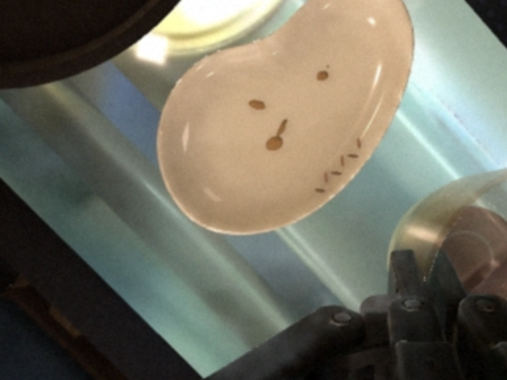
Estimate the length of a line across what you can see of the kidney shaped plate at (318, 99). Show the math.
Real size ≈ 18.8 cm
Edge pixels: (166, 186), (414, 48)
Size in the image = √((414 − 166)² + (186 − 48)²) = 284 px
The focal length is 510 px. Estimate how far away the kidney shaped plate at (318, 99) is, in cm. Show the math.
Depth = focal length × real size / size in the image = 510 × 18.8 / 284 = 33.8 cm
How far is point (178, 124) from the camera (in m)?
0.341
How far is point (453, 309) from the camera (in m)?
0.133
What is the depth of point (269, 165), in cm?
35.1
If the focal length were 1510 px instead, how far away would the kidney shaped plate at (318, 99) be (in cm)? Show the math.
Depth = focal length × real size / size in the image = 1510 × 18.8 / 284 = 100.0 cm
